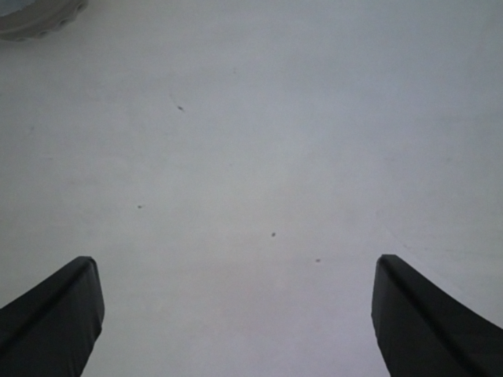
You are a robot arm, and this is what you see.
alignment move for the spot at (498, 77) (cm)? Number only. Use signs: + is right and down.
18.0, -2.7
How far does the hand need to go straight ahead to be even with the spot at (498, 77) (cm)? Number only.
20.4
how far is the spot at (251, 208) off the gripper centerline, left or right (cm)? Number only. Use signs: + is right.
0.4
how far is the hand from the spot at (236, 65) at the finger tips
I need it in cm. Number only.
23.7
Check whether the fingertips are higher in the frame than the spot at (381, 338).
yes
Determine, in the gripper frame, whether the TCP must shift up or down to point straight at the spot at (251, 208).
down
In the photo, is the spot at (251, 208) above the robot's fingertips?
yes
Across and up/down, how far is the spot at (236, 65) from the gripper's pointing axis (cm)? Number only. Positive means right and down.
-0.7, -3.1
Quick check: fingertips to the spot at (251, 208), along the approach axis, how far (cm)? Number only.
16.5
